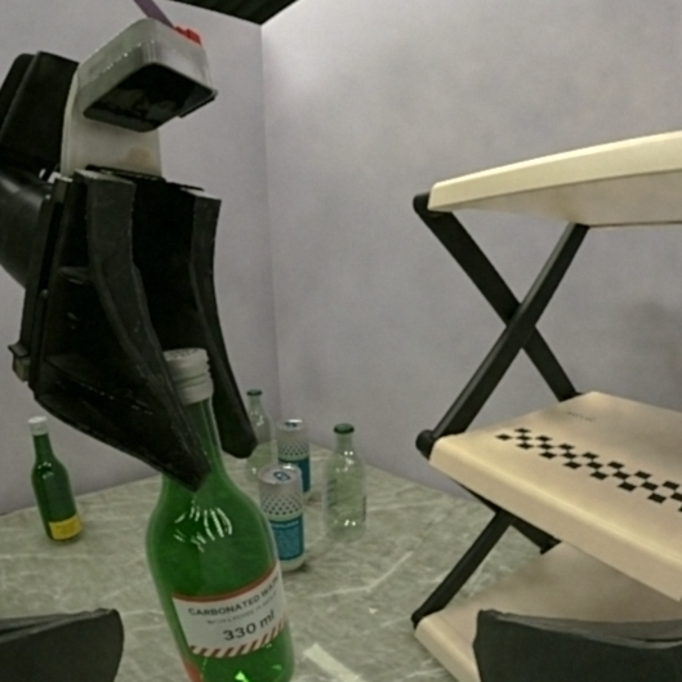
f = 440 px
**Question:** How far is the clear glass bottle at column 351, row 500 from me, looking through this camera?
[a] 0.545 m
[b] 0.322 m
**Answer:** [a]

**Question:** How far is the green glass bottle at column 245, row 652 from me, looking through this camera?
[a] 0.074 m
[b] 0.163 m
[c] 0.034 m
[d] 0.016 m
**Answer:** [b]

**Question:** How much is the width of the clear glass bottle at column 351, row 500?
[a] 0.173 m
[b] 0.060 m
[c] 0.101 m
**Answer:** [b]

